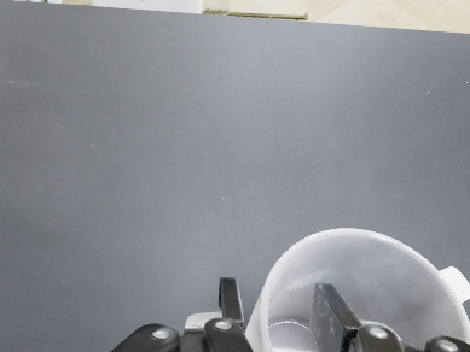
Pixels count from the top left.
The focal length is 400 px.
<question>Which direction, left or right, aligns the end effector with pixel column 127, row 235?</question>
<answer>Left.</answer>
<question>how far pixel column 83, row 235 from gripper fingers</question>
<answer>Approximately 18.4 centimetres.</answer>
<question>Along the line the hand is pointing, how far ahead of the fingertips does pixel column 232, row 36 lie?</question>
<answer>Approximately 29.7 centimetres.</answer>
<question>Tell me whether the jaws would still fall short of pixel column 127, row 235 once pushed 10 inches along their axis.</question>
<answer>No.</answer>
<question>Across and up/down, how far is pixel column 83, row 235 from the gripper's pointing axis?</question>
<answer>12.1 centimetres left; 1.3 centimetres down.</answer>
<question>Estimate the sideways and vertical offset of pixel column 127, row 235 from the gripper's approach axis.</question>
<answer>8.8 centimetres left; 1.4 centimetres down.</answer>
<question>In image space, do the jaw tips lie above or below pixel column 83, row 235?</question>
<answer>Below.</answer>
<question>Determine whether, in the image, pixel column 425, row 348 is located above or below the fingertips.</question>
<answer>Below.</answer>
